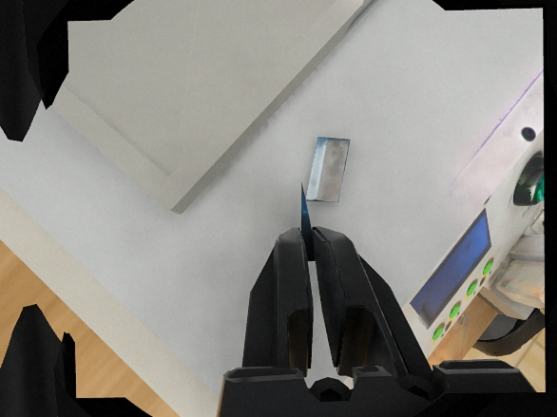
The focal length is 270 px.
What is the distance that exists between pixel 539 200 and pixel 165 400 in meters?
0.273

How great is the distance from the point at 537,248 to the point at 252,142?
0.786 ft

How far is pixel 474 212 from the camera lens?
0.147 meters

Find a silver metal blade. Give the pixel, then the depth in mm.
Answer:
(326, 175), 149 mm

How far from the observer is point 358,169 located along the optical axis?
153 mm

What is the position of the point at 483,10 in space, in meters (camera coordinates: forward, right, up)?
(0.174, 0.126, 0.121)

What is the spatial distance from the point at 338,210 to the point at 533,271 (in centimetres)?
18.1

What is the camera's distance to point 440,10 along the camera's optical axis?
0.174m

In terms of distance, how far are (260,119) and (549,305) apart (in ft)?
0.451

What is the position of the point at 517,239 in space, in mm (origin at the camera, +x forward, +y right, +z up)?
(227, 207, -28)

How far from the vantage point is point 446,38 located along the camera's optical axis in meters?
0.170

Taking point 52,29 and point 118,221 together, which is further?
point 118,221

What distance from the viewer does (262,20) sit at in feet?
0.491

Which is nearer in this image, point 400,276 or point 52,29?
point 52,29

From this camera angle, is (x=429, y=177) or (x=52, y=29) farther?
(x=429, y=177)

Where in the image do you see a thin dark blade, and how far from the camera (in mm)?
(309, 244), 106 mm

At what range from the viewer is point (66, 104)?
138 millimetres

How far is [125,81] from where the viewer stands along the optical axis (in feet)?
0.470

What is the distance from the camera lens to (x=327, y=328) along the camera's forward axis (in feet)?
0.264
